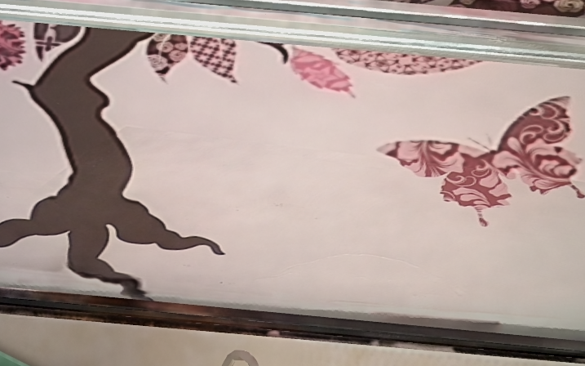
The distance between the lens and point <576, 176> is 3.01 m.
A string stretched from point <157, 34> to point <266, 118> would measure 0.15 m.
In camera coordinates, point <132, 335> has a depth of 3.07 m.
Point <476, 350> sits 3.13 m from the camera.
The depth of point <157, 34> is 2.85 m.
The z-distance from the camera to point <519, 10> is 2.82 m.
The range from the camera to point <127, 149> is 2.98 m.
